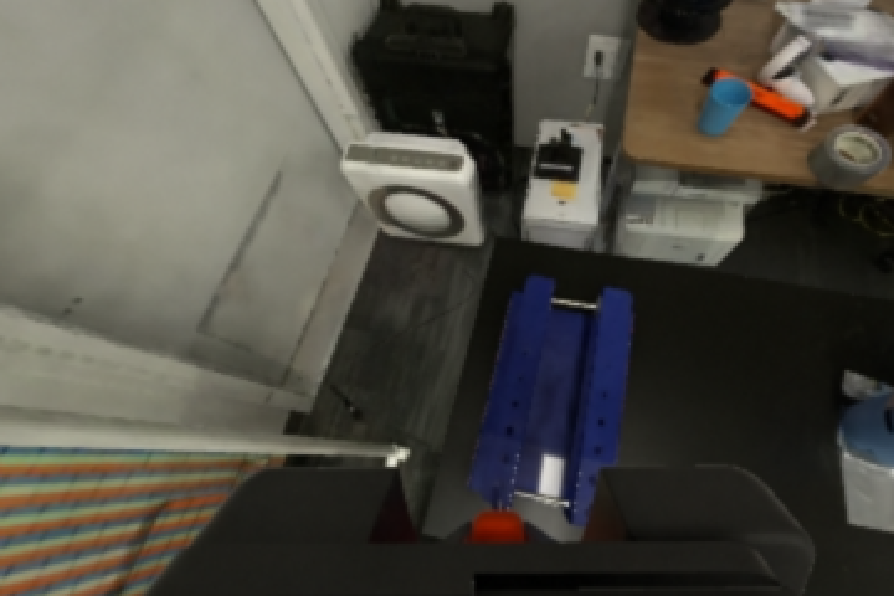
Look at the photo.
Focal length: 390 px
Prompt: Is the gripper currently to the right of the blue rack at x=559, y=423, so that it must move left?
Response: No.

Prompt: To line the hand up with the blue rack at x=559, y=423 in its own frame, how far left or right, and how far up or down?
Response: 64 millimeters right and 111 millimeters down.

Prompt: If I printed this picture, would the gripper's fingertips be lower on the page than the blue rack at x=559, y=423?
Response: Yes.

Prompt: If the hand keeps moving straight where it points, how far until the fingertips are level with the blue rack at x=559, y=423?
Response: Approximately 210 millimeters.

